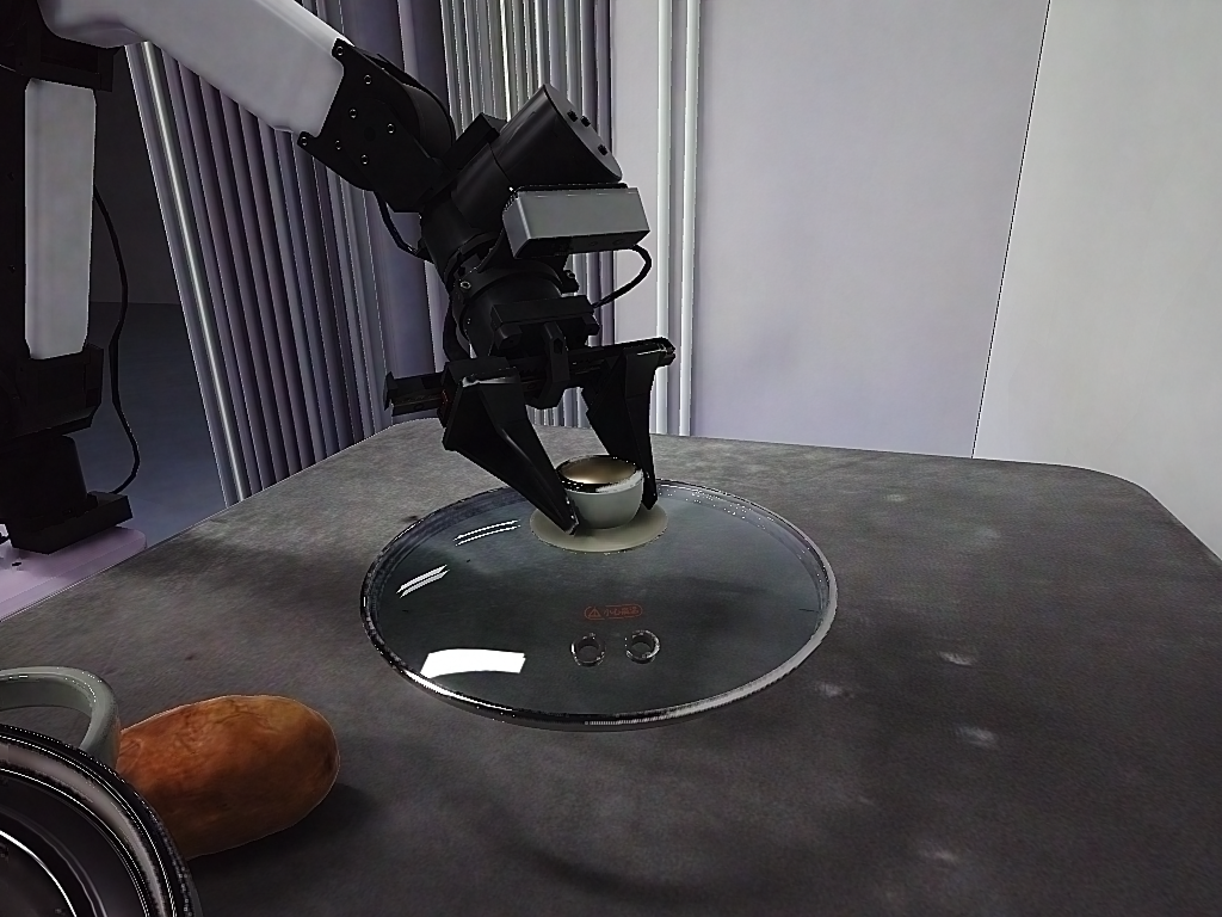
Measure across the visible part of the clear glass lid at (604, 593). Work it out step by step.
True size ≈ 22.8 cm
Edge pixels: (360, 593), (837, 593)
Size in the image = 837 - 360 = 477 px
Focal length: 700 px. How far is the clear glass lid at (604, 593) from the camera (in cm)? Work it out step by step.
Distance from the camera = focal length * true size / size in the image = 700 * 22.8 / 477 = 33.5 cm
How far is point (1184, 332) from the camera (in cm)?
58.7
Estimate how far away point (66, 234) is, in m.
0.474
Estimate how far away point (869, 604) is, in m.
0.449
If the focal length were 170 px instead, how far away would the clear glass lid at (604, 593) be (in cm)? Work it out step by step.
Distance from the camera = focal length * true size / size in the image = 170 * 22.8 / 477 = 8.1 cm
